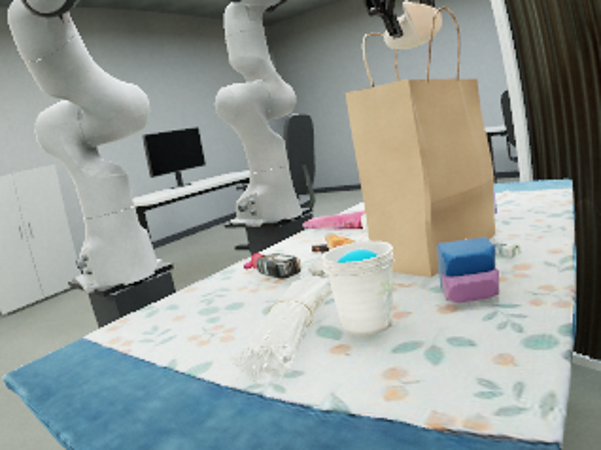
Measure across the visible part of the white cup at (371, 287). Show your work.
Real size: about 6.2 cm
Edge pixels: (333, 294), (392, 284)
Size in pixels = sqrt((392 - 333)^2 + (294 - 284)^2) = 60 px
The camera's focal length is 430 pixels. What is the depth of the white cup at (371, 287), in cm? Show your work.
Depth = focal length * real size / size in pixels = 430 * 6.2 / 60 = 44.4 cm
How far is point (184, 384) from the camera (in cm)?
39.1
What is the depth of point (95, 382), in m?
0.410
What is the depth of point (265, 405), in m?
0.338
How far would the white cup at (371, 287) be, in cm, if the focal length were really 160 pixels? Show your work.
Depth = focal length * real size / size in pixels = 160 * 6.2 / 60 = 16.5 cm
